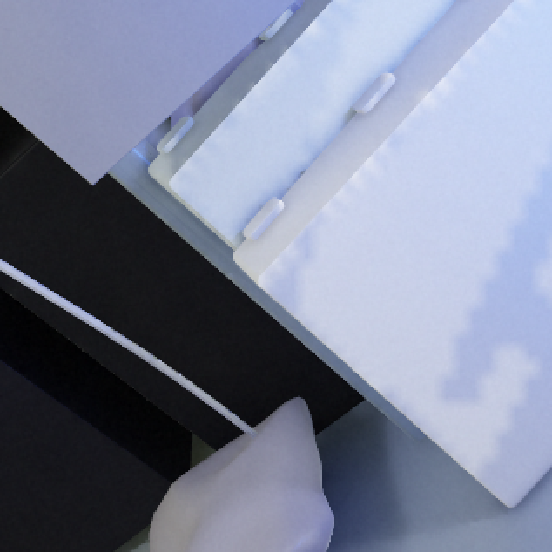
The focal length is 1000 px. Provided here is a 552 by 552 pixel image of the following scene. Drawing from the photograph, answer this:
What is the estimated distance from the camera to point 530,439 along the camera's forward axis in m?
0.850

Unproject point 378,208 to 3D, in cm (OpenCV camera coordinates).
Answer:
(7.7, -5.1, 74.6)

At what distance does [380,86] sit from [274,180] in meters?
0.112

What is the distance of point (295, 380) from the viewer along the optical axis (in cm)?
112.4

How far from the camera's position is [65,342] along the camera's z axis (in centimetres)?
125.3

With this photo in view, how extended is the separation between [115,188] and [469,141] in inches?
15.23

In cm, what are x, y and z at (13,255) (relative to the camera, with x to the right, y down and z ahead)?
(-26.3, -2.1, 102.8)

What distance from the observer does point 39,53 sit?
0.673m

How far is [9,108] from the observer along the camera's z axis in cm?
69.2

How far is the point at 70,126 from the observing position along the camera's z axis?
70.0 cm

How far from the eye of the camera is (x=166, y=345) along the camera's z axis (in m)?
1.093

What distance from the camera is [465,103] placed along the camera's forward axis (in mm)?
742

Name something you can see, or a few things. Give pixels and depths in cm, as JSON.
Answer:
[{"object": "foam block", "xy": [526, 110], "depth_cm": 75.9}]

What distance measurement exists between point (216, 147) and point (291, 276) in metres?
0.122
